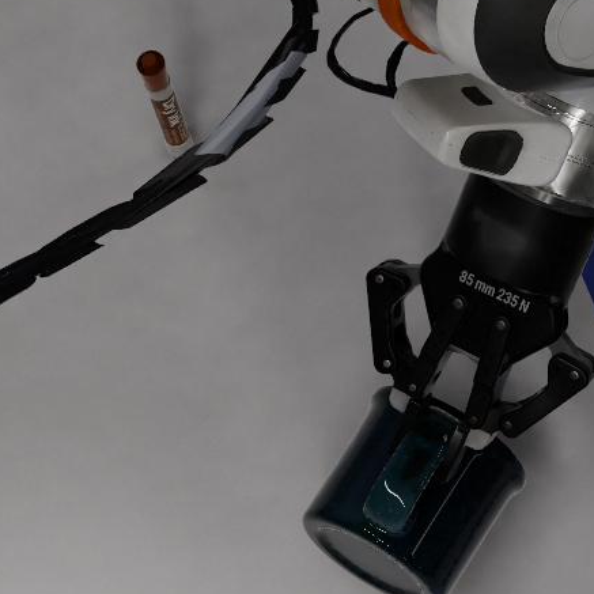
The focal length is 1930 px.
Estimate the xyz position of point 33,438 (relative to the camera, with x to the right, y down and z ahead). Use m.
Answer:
(-0.171, 0.092, 1.245)

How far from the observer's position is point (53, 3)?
1362 millimetres

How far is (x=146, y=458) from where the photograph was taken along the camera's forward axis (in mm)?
1232

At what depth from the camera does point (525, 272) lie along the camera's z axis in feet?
3.248

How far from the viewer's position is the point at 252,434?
1231 millimetres

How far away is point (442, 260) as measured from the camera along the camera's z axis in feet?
3.377

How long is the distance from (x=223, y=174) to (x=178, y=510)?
234 millimetres

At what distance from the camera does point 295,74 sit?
82.1 centimetres

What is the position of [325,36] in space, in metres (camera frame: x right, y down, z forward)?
(0.019, -0.178, 1.330)

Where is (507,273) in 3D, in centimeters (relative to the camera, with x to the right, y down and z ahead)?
(10.8, -1.2, 99.0)

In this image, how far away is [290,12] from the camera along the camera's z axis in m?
1.340

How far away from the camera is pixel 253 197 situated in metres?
1.292

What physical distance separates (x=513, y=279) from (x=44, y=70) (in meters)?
0.477

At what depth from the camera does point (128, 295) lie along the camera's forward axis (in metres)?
1.275

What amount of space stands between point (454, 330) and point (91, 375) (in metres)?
0.317
